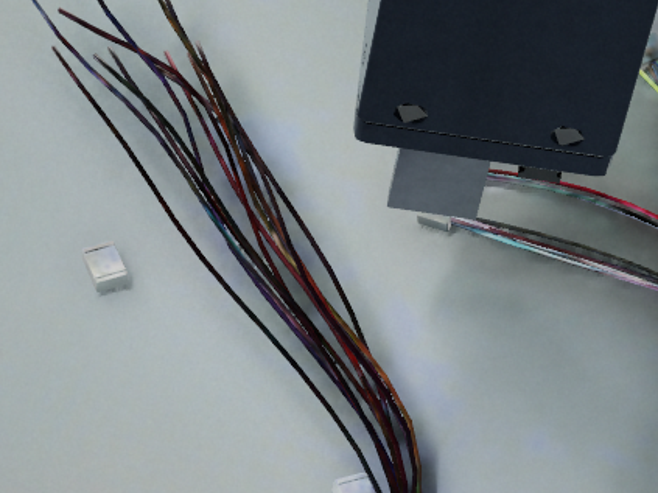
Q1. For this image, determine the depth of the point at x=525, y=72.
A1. 76.6 cm

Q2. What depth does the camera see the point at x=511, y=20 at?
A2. 75.5 cm

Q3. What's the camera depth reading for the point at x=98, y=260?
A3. 91.5 cm

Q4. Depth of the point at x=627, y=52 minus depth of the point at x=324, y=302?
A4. -14.0 cm

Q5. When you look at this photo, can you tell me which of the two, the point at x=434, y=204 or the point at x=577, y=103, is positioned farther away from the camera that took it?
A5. the point at x=434, y=204

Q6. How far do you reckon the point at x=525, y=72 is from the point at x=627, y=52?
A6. 1.8 cm

